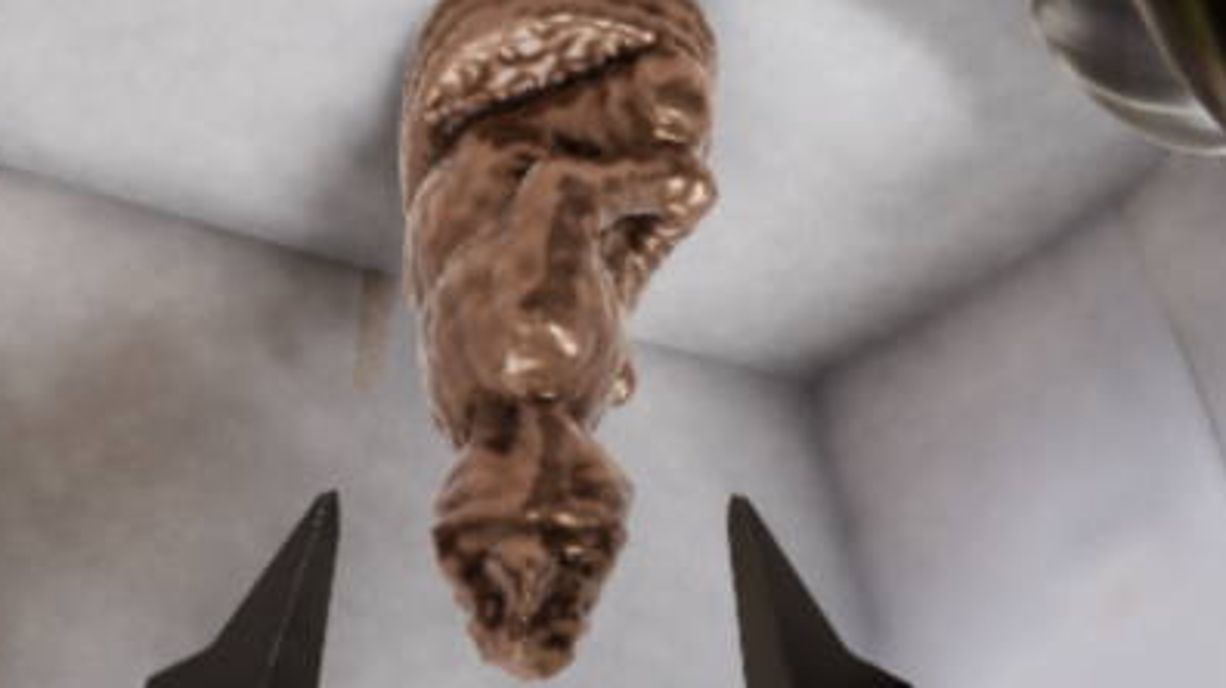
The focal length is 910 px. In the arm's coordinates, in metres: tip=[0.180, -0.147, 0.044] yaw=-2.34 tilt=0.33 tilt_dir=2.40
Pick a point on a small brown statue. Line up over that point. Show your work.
Small brown statue: at (561, 209)
Going straight down, the gripper lands at: (532, 160)
Error right in the image ≈ 0.004 m
Error up in the image ≈ 0.026 m (measured parallel to the ground, though from here the point appears below the landing spot)
Image right, in the arm's axes = (cos(yaw), sin(yaw)) = (cos(-2.34), sin(-2.34)) = (-0.696, -0.718)
Image up, in the arm's axes = (-sin(yaw), cos(yaw)) = (0.718, -0.696)
Move = error right × image right + error up × image up = 0.004 × (-0.696, -0.718) + 0.026 × (0.718, -0.696) = (0.016, -0.021) m
New position = tip + move = (0.180, -0.147) + (0.016, -0.021) = (0.196, -0.168) m
Distance to move = √(0.016² + (-0.021)²) = 0.026 m
Lined up already (within 0.02 m)? 0.026 ≥ 0.02, so no
